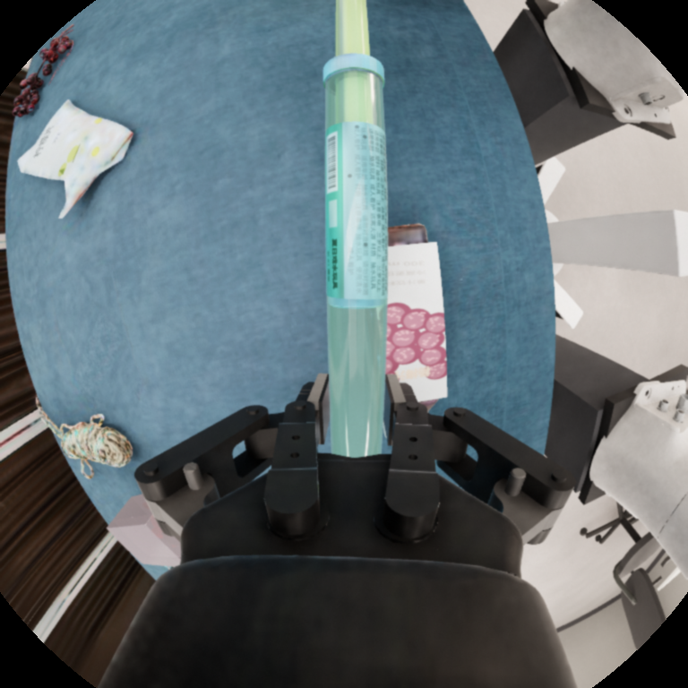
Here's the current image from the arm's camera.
The lateral move that lines the hand up with the white snack bag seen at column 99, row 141 is 25.7 centimeters left.
To be level with the white snack bag, the gripper must still advance 6.3 centimeters.
